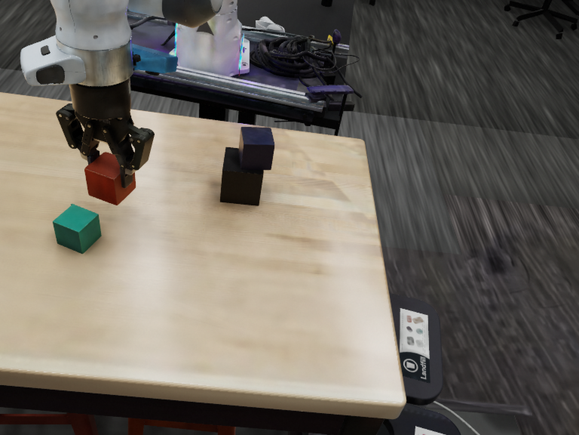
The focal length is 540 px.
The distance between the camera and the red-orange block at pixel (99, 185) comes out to 0.78 meters.
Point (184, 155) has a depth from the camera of 0.98 meters.
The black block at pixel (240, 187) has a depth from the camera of 0.88 meters.
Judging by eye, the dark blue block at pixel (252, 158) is 0.85 meters from the camera.
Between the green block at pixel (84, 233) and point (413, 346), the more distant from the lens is point (413, 346).
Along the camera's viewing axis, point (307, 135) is 1.09 meters out.
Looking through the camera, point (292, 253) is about 0.84 meters away.
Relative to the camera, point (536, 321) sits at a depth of 2.15 meters.
